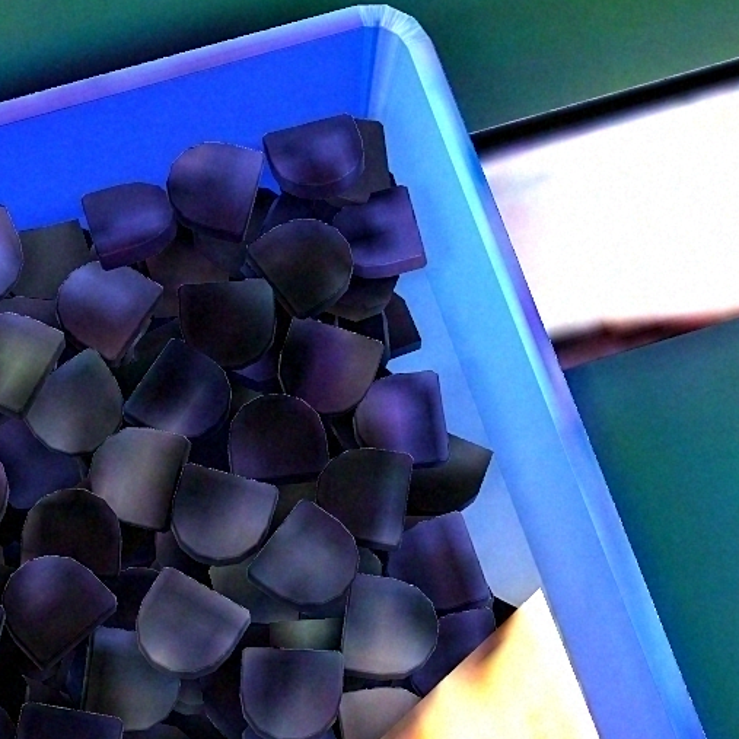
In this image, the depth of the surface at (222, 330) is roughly 57.1 cm.
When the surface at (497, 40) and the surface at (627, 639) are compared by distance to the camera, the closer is the surface at (627, 639).
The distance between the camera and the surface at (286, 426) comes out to 56.4 cm.
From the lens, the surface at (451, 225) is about 58.2 cm away.
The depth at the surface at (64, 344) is 56.6 cm.
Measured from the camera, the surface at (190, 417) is 56.4 cm away.
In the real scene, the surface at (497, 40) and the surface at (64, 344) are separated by 13.2 cm, point to point.
